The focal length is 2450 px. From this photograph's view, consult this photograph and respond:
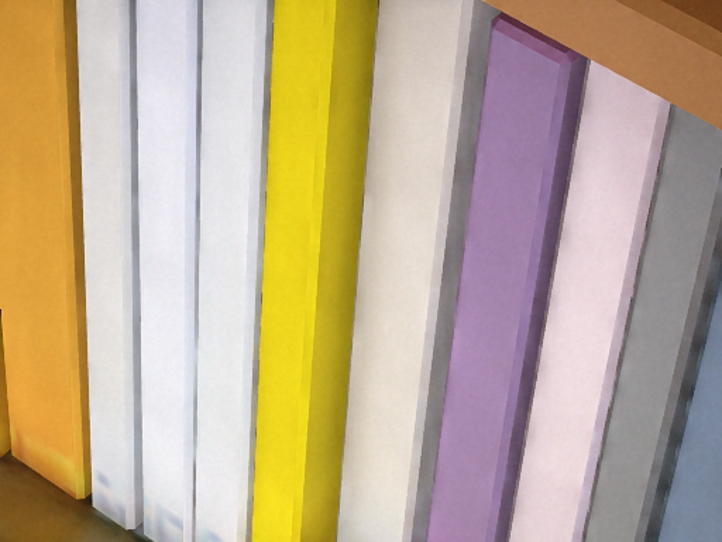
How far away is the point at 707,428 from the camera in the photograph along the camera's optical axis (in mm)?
481

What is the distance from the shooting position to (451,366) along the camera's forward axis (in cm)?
50.6

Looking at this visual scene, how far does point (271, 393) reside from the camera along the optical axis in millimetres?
531

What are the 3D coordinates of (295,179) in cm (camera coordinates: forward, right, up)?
(48.0, -1.3, 1.8)

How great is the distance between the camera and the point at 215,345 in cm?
53.0

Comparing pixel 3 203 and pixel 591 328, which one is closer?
pixel 591 328

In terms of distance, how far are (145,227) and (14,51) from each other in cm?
4.6

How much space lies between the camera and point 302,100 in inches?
18.27

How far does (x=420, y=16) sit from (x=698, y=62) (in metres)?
0.13

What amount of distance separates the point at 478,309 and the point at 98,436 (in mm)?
127

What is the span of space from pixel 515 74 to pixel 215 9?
6.0 centimetres

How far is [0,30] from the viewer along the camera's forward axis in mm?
501

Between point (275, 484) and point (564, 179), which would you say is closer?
point (564, 179)

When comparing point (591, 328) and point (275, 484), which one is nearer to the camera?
point (591, 328)

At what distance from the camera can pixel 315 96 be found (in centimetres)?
46.1

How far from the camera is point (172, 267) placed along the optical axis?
518 mm

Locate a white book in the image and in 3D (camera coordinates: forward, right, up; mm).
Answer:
[169, 167], at (497, -39, 21)

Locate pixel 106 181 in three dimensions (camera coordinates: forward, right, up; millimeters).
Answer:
(511, -53, 19)
